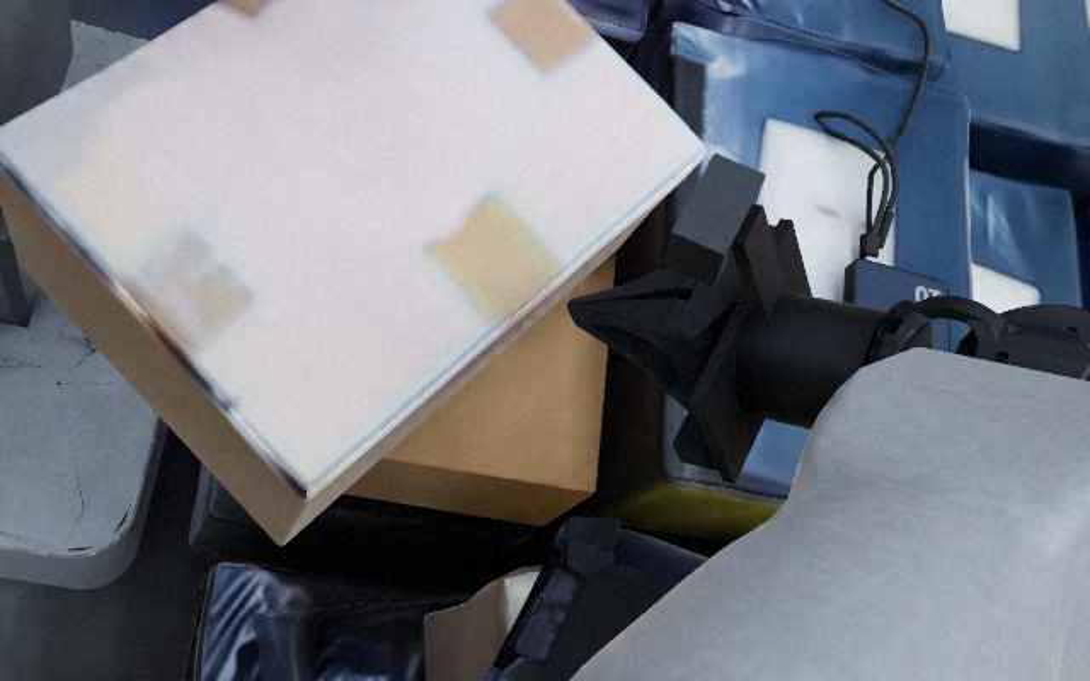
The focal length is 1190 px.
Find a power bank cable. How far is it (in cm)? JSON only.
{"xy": [877, 228], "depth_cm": 79.4}
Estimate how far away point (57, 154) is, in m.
0.572
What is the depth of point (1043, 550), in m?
0.315
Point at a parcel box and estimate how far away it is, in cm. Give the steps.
Position in the image: (441, 147)
Edge pixels: (193, 15), (497, 355)
Apparent size = sqrt((497 - 193)^2 + (355 - 15)^2) = 456 px
Actual size ≈ 23.6 cm
Depth = focal length * actual size / apparent size = 1190 * 23.6 / 456 = 61.6 cm
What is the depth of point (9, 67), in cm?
69.7
